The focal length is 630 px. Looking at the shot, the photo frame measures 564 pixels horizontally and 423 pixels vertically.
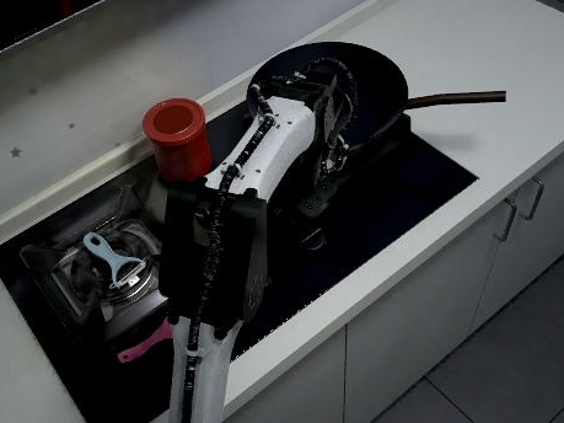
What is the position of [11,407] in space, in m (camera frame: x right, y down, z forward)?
(-0.397, 0.288, 0.900)

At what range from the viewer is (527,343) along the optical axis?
1779 millimetres

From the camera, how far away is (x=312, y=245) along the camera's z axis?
3.361ft

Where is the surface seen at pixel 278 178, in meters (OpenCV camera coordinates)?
(-0.004, -0.034, 0.664)

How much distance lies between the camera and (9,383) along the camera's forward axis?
0.925 metres

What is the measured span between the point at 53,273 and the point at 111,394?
25.0 centimetres

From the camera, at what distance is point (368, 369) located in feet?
4.245

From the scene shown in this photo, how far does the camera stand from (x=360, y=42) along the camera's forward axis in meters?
1.380

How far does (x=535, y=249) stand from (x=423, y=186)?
2.067 ft

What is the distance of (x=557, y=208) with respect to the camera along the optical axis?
1.497 meters

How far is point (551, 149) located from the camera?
1.148 m

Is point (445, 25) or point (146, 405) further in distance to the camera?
point (445, 25)

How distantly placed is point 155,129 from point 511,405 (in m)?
1.201

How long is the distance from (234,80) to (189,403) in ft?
2.607

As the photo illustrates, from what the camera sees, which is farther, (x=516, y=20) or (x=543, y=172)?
(x=516, y=20)

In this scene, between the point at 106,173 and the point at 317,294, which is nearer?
the point at 317,294

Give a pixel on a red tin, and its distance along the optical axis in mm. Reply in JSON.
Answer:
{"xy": [175, 119], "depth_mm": 1073}

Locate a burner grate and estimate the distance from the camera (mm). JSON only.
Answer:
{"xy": [98, 333], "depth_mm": 933}

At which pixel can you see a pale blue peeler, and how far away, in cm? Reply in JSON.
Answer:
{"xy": [116, 260], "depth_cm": 99.9}

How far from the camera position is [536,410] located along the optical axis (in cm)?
166.3
